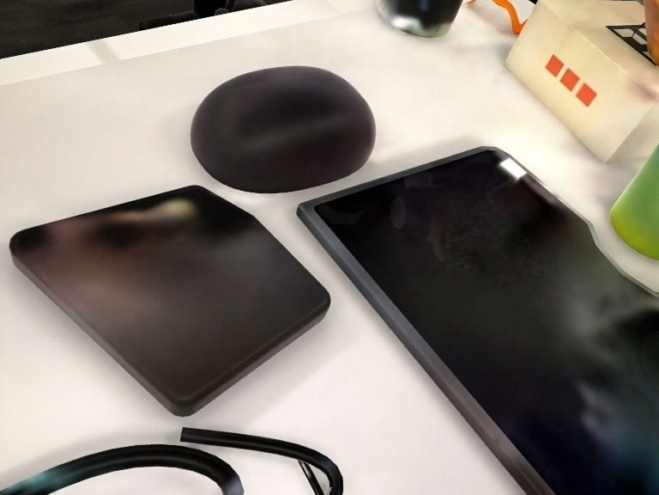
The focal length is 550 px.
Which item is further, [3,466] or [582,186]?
[582,186]

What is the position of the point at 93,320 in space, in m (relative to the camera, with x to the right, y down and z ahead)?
(-0.092, 0.029, 0.214)

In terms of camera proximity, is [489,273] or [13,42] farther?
[13,42]

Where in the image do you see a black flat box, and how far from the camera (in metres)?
[165,303], 0.226 metres

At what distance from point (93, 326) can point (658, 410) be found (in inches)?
10.25

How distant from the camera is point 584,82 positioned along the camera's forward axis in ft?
1.374

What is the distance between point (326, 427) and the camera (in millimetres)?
227

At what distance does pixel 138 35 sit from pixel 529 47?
0.309 meters

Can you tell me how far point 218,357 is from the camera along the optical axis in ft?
0.711

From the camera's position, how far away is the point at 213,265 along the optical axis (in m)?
0.245

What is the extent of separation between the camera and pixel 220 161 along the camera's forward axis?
29.2 centimetres

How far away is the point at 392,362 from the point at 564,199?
19.7 cm

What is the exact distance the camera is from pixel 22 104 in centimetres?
30.2

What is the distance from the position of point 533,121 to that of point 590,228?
0.405ft

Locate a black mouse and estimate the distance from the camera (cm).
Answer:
(293, 148), 29.3 cm

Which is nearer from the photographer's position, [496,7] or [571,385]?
[571,385]

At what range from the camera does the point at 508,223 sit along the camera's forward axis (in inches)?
12.90

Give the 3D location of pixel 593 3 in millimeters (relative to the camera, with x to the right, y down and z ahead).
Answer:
(223, -206, 465)

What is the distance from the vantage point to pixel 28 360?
0.213 metres
